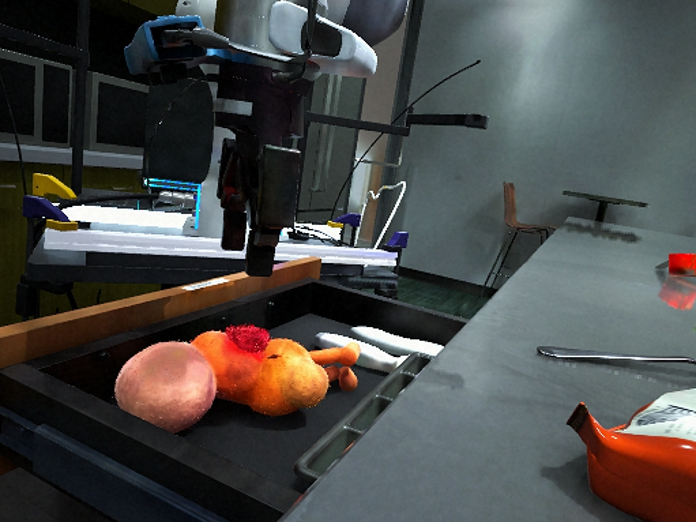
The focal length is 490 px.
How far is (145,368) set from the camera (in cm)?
38.6

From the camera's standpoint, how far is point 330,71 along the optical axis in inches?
16.05

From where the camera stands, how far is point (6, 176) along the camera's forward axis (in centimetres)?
157.0

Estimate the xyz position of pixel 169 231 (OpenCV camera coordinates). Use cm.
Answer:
(-33.5, -5.6, 93.5)

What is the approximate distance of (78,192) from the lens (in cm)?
130.6

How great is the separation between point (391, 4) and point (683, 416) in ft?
1.326

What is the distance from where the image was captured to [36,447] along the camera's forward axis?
34.1 centimetres

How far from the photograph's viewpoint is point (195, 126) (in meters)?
1.322

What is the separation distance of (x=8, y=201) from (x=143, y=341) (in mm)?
1455

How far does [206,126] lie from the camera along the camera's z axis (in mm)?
1332

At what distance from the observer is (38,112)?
1.760 m

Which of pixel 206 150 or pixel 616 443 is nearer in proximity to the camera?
pixel 616 443

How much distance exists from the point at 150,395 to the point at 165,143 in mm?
1078

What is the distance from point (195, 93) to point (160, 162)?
0.209 meters

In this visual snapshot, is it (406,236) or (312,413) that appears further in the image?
(406,236)

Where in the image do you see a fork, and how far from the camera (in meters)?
(647, 359), 0.363 meters

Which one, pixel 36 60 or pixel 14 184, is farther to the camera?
pixel 36 60

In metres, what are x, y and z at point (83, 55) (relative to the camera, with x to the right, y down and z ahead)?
(-0.655, -0.511, 1.238)
